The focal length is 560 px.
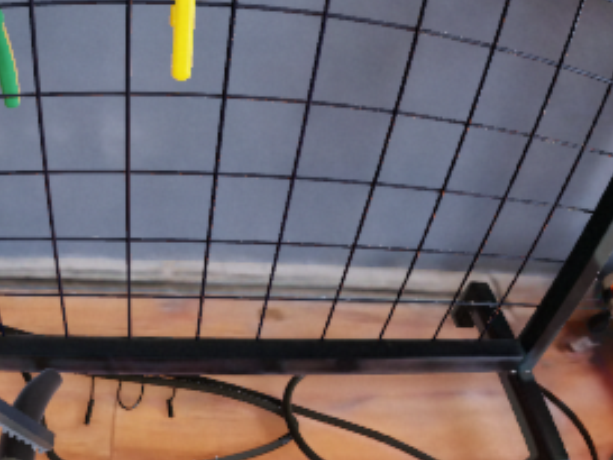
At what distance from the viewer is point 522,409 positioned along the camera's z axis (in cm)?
64.5

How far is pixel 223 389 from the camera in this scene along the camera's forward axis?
61.8 cm

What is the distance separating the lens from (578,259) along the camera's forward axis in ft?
1.895

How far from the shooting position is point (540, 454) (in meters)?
0.596

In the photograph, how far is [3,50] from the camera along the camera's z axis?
0.372 meters

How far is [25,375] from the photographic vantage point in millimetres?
572

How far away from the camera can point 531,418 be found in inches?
24.64

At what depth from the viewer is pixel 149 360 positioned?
53.5cm

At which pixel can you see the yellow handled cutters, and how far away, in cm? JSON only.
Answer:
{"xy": [183, 12], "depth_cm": 31.5}
